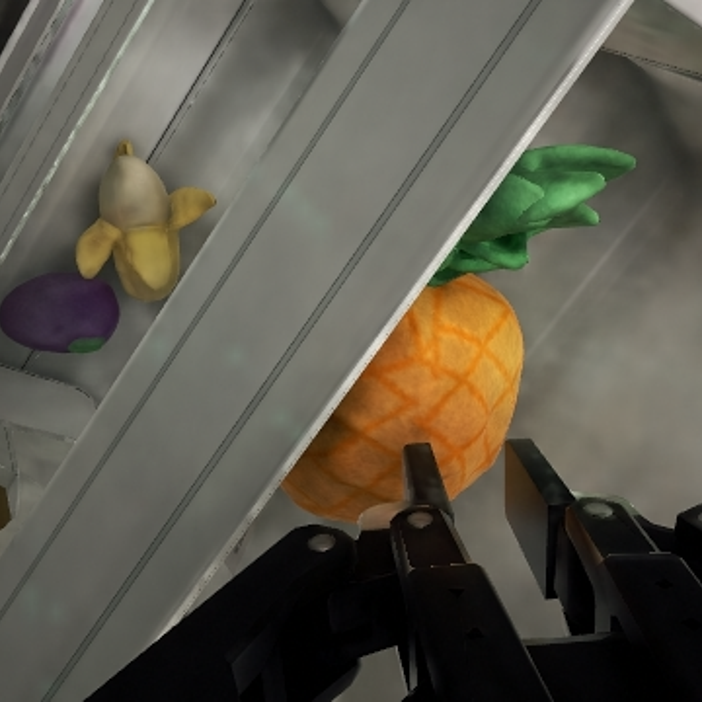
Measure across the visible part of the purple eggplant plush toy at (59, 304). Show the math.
Real size ≈ 6.1 cm
Edges: (59, 271), (59, 352)
Size in the image = 352 - 271 = 81 px
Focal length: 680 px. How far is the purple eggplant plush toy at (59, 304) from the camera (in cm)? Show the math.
Depth = focal length · real size / size in the image = 680 · 6.1 / 81 = 51.2 cm
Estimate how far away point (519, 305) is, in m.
0.302
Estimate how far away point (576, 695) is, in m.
0.086
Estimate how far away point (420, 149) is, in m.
0.166
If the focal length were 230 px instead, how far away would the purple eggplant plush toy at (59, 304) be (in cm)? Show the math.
Depth = focal length · real size / size in the image = 230 · 6.1 / 81 = 17.3 cm
